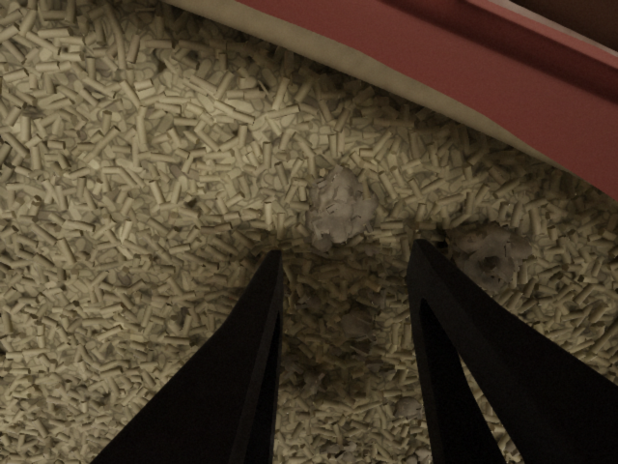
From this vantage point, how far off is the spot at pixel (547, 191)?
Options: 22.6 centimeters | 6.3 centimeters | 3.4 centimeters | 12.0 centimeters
12.0 centimeters
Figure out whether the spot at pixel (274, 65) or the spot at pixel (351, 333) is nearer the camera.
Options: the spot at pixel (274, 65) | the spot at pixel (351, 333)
the spot at pixel (274, 65)
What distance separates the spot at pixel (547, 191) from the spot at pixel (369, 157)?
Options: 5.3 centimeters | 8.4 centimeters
5.3 centimeters
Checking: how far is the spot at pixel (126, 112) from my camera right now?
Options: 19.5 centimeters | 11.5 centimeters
11.5 centimeters
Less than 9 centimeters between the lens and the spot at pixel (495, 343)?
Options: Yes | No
Yes
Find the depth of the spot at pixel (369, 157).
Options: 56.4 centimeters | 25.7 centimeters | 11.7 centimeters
11.7 centimeters
